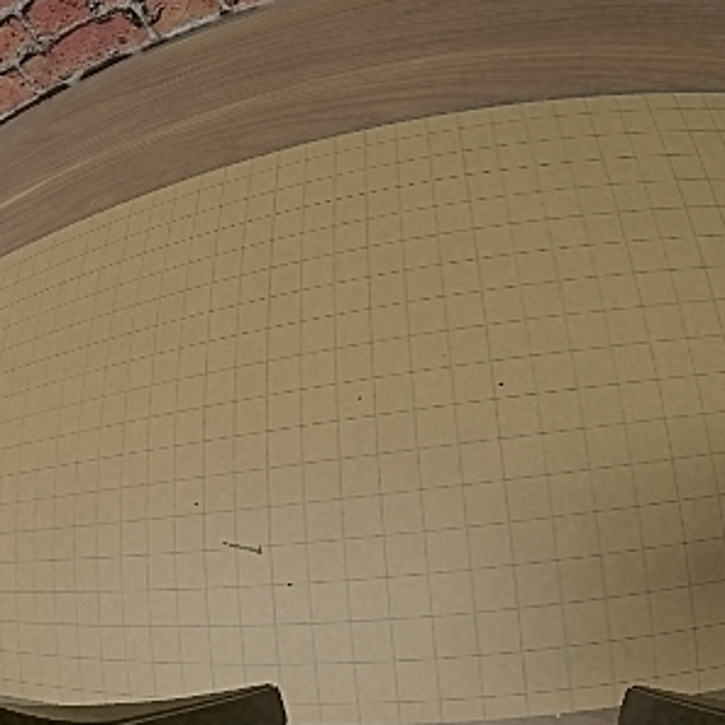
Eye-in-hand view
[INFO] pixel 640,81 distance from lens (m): 0.417
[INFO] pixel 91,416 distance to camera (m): 0.445
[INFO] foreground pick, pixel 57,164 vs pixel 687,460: pixel 687,460
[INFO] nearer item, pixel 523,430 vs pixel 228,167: pixel 523,430
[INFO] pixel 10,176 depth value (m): 0.639
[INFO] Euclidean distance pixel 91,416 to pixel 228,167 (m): 0.240
